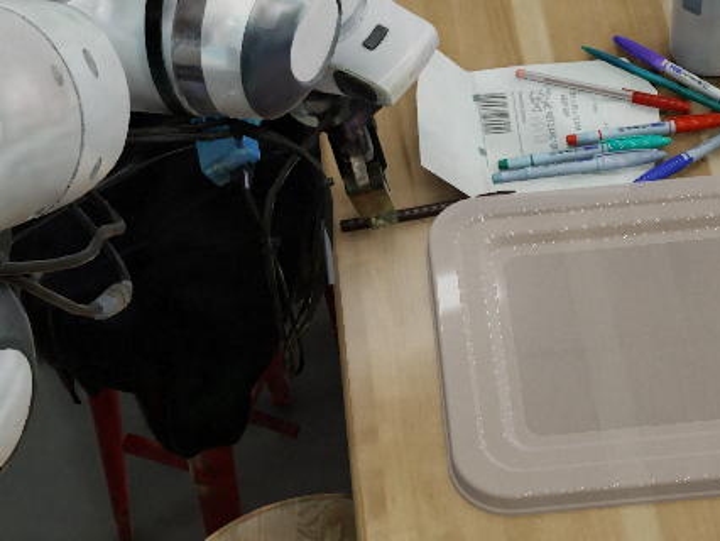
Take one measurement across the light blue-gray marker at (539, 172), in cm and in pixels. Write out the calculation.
Real size ≈ 9.0 cm
Edge pixels: (491, 179), (603, 163)
Size in the image = sqrt((603 - 491)^2 + (179 - 163)^2) = 113 px
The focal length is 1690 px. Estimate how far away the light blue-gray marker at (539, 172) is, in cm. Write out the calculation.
Depth = focal length * real size / size in the image = 1690 * 9.0 / 113 = 134.6 cm
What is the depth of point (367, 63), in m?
1.118
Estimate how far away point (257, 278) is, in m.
1.645
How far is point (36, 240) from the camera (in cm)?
168.5
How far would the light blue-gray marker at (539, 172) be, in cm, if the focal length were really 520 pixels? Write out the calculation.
Depth = focal length * real size / size in the image = 520 * 9.0 / 113 = 41.4 cm
